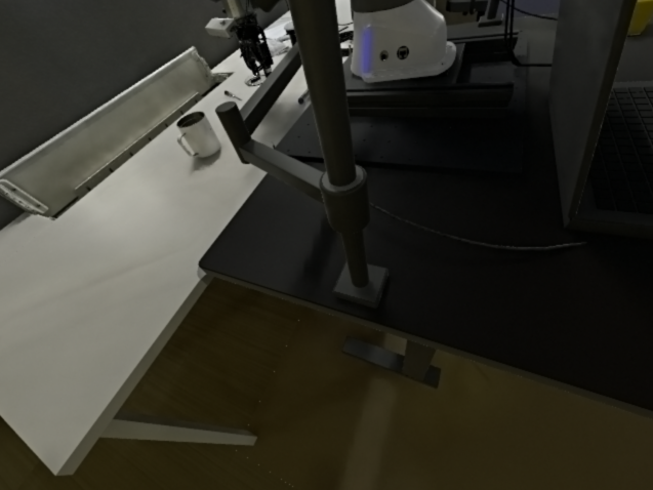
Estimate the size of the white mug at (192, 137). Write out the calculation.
Actual size ~ 10.4 cm
Endpoints: (179, 145), (212, 127)
Size in pixels = sqrt((212 - 179)**2 + (145 - 127)**2) = 38 px
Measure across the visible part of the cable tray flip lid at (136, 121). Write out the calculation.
Actual size ~ 92.0 cm
Endpoints: (12, 202), (212, 72)
Size in pixels = sqrt((212 - 12)**2 + (202 - 72)**2) = 239 px
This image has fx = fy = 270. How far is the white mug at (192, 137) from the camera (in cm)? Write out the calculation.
Depth = focal length * actual size / size in pixels = 270 * 10.4 / 38 = 73.9 cm
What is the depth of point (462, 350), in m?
0.284
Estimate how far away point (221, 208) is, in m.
0.629
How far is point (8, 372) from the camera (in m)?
0.473
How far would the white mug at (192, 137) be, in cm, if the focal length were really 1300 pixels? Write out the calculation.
Depth = focal length * actual size / size in pixels = 1300 * 10.4 / 38 = 355.8 cm
